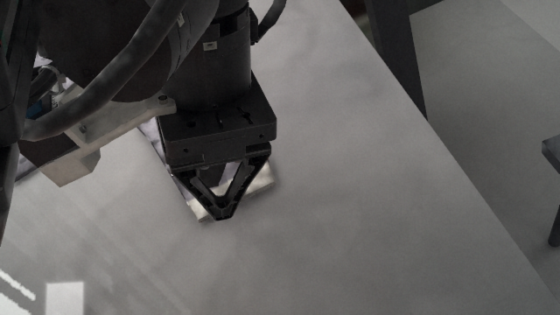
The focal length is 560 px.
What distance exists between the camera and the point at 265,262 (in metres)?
0.379

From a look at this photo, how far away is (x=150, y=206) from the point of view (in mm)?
450

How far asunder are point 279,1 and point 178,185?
17.8cm

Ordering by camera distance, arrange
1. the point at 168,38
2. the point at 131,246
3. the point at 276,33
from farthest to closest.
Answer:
1. the point at 276,33
2. the point at 131,246
3. the point at 168,38

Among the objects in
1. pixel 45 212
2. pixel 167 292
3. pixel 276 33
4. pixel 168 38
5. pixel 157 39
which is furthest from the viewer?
pixel 276 33

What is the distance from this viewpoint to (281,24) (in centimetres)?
56.1

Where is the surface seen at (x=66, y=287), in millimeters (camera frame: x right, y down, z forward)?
(-160, 98, 421)

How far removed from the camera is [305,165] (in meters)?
0.426

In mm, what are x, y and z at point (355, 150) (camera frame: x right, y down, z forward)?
(57, -6, 420)

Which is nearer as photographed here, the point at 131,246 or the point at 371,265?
the point at 371,265

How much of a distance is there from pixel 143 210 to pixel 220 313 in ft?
0.409

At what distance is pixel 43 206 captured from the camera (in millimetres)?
491

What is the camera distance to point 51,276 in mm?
433

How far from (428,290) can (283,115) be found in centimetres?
19.9

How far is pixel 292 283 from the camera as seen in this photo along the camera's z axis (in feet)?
1.187

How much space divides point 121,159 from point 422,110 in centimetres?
64.9

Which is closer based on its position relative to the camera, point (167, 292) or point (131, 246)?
point (167, 292)

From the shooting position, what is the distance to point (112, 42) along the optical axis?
0.710 feet

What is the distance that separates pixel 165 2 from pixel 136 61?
0.022m

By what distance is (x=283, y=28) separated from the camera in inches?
21.87

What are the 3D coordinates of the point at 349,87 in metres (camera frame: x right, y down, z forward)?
(0.058, -0.058, 0.468)

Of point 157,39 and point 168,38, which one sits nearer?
point 157,39

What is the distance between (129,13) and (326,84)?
0.290 metres
